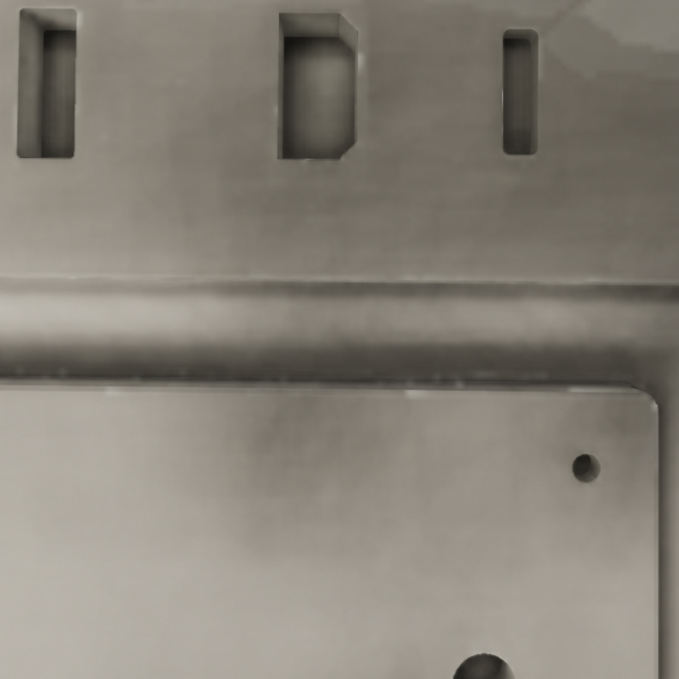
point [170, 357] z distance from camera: 0.122 m.
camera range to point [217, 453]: 0.115 m.
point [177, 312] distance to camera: 0.122 m.
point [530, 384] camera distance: 0.121 m.
